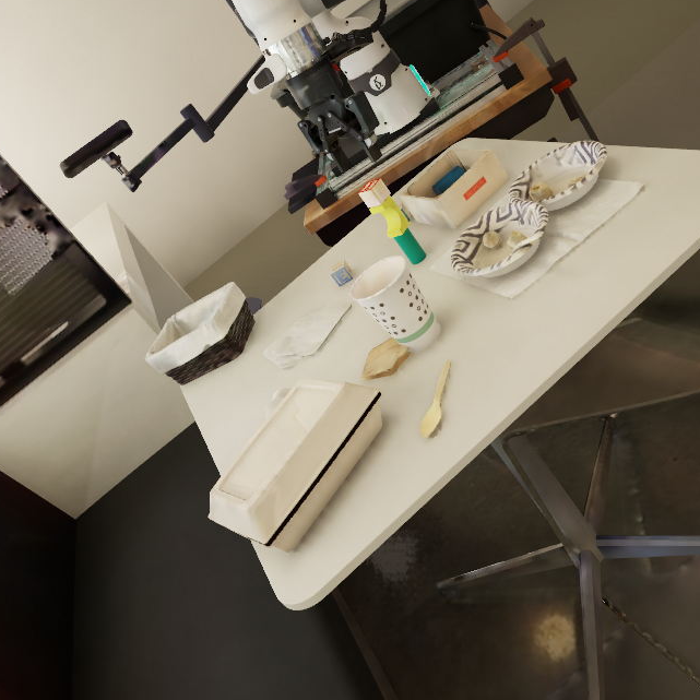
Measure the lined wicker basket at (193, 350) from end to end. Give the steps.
Real size ~ 21.2 cm
Edge pixels: (151, 366), (251, 310)
Apparent size = sqrt((251 - 151)**2 + (366 - 310)**2) = 115 px
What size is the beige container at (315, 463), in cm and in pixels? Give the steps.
Real size ~ 21.4 cm
Edge pixels: (241, 534), (351, 383)
Apparent size = sqrt((351 - 241)**2 + (534 - 383)**2) = 187 px
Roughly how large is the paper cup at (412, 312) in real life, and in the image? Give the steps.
Real size ~ 13.3 cm
Edge pixels: (368, 268), (437, 337)
Apparent size = sqrt((437 - 368)**2 + (337 - 268)**2) = 98 px
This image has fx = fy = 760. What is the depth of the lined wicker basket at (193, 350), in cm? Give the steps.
Depth = focal length * real size / apparent size = 760 * 21.2 / 115 = 140.1 cm
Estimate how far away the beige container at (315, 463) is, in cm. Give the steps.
Depth = focal length * real size / apparent size = 760 * 21.4 / 187 = 87.0 cm
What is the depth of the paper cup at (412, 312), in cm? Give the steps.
Depth = focal length * real size / apparent size = 760 * 13.3 / 98 = 103.1 cm
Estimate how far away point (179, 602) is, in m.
1.35
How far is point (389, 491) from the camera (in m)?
0.84
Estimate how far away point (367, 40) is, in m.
1.14
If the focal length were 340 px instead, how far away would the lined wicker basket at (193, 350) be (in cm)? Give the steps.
Depth = focal length * real size / apparent size = 340 * 21.2 / 115 = 62.7 cm
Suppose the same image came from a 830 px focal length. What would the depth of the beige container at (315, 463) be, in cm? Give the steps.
Depth = focal length * real size / apparent size = 830 * 21.4 / 187 = 95.0 cm
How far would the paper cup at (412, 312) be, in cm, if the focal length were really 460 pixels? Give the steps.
Depth = focal length * real size / apparent size = 460 * 13.3 / 98 = 62.4 cm
